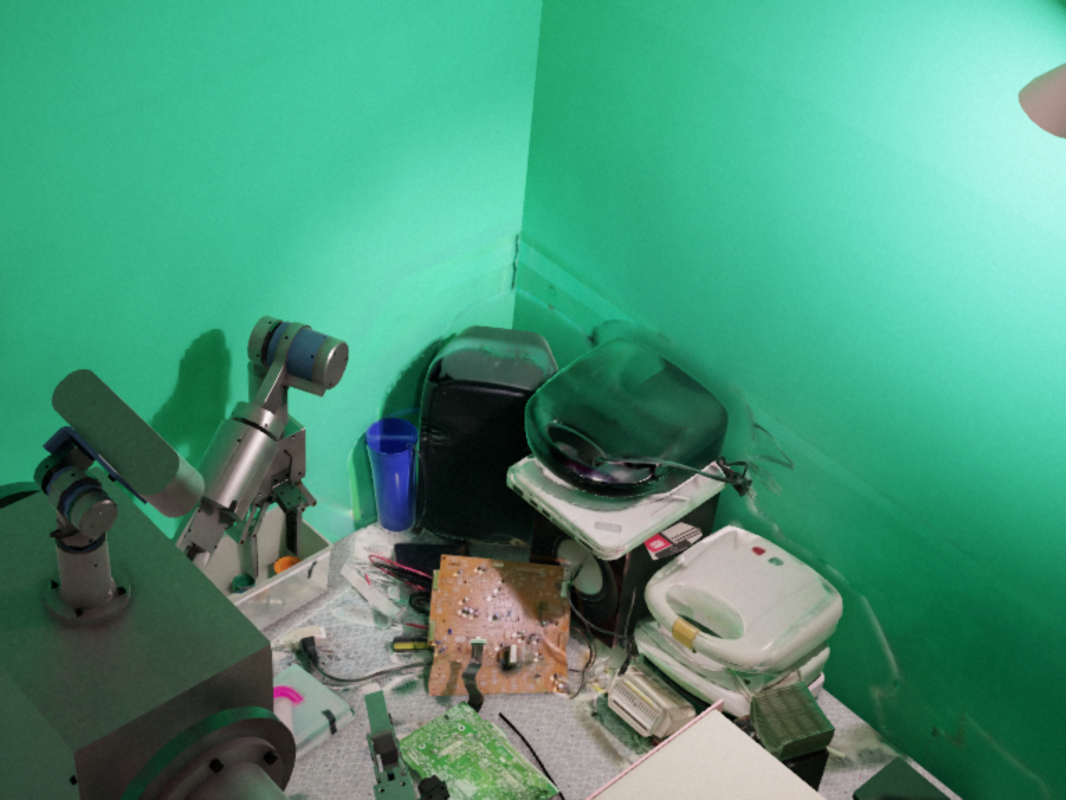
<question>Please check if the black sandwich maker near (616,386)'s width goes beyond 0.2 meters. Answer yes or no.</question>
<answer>Yes.</answer>
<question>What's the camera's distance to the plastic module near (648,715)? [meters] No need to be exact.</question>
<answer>Close to 2.1 meters.</answer>
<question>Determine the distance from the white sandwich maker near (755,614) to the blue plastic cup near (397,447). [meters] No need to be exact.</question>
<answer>approx 0.6 meters</answer>
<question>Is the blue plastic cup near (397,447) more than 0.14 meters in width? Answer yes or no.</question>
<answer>No.</answer>
